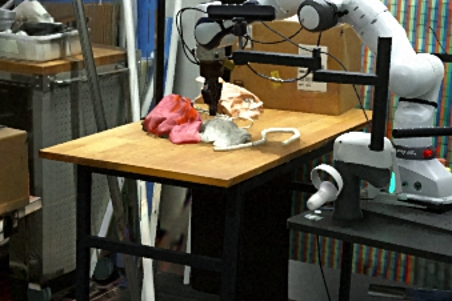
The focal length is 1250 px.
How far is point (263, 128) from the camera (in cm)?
397.5
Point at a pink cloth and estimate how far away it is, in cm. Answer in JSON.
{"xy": [179, 123], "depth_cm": 374.9}
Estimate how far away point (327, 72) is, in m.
3.02
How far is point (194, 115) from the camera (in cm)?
373.9
